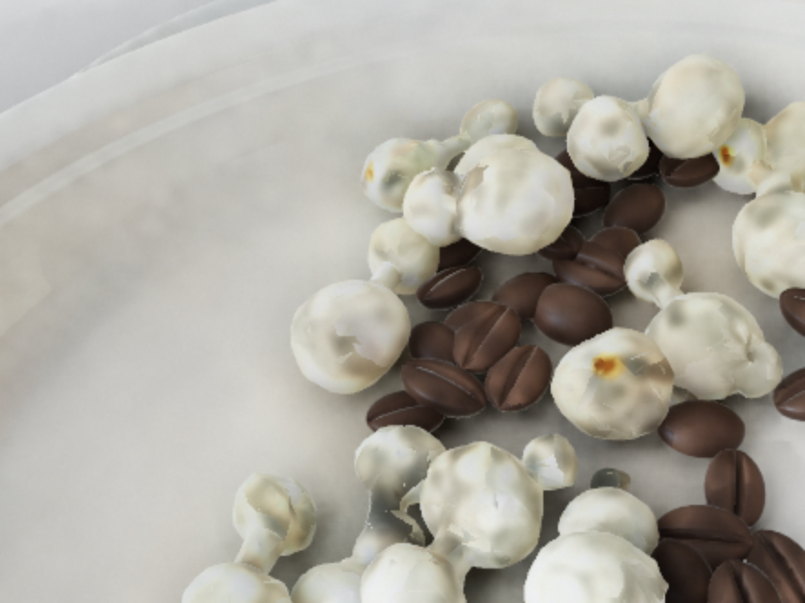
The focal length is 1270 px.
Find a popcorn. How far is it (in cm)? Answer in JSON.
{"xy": [696, 324], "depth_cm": 15.5}
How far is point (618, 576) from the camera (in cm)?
13.4
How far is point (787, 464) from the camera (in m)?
0.156
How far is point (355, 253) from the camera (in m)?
0.184
